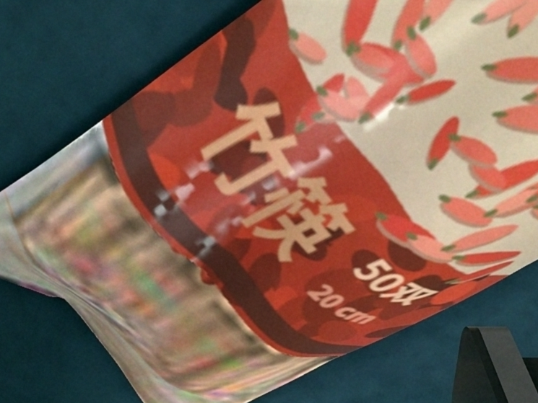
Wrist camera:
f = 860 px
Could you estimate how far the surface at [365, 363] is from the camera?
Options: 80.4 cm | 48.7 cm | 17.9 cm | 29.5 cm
29.5 cm
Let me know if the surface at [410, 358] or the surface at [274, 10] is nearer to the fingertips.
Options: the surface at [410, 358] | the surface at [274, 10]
the surface at [274, 10]
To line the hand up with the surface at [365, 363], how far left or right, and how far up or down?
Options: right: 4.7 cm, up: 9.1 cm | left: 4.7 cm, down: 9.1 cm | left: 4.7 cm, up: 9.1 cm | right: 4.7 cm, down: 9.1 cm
right: 4.7 cm, down: 9.1 cm
